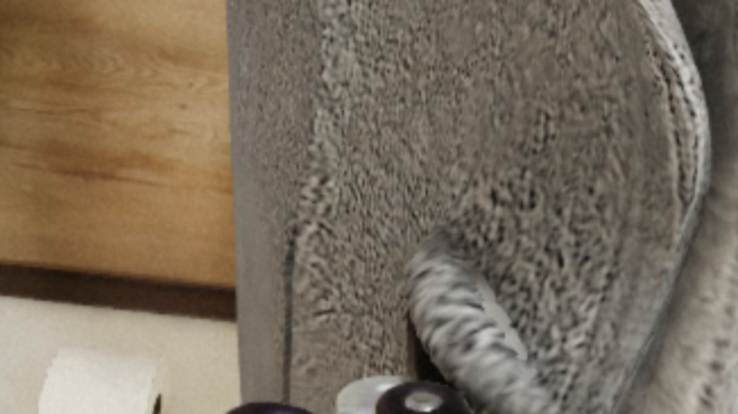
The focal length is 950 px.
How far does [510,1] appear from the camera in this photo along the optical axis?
14.4cm

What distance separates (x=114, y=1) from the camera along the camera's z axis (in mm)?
1325

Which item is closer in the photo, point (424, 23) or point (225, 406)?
point (424, 23)

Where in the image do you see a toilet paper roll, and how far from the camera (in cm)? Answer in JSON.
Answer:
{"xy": [105, 412], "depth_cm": 92.3}

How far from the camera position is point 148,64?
135.2 centimetres

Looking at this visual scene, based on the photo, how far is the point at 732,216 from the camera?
0.115m

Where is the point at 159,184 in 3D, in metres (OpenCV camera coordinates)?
(-0.312, -0.034, 1.406)

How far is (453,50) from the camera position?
160mm

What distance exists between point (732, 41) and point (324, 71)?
0.327ft

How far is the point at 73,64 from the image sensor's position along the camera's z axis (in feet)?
4.441

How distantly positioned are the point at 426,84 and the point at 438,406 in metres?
0.066

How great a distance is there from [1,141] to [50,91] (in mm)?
110

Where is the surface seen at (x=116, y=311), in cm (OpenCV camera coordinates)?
(-36.0, 14.8, 135.5)

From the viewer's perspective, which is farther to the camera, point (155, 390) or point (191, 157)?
point (191, 157)

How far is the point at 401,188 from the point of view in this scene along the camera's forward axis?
174mm

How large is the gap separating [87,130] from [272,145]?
3.845 ft

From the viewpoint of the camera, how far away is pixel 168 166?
139.8 cm

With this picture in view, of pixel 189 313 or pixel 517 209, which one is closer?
pixel 517 209
